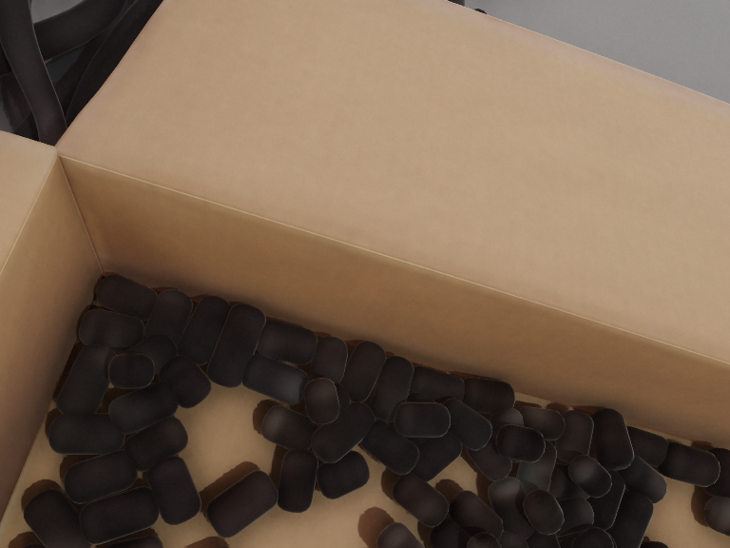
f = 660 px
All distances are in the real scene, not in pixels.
Question: Please compute the straight-line distance between the point at (493,175) and the point at (48,46).
Answer: 202 mm

Question: How far back from the lens is the point at (226,547)?
Answer: 246 mm

Question: the point at (566,414) or the point at (438,224) nearer to camera
Answer: the point at (438,224)

Question: Tell me how far into the scene the point at (48,46) sits, measured from the camera.
Answer: 287 mm

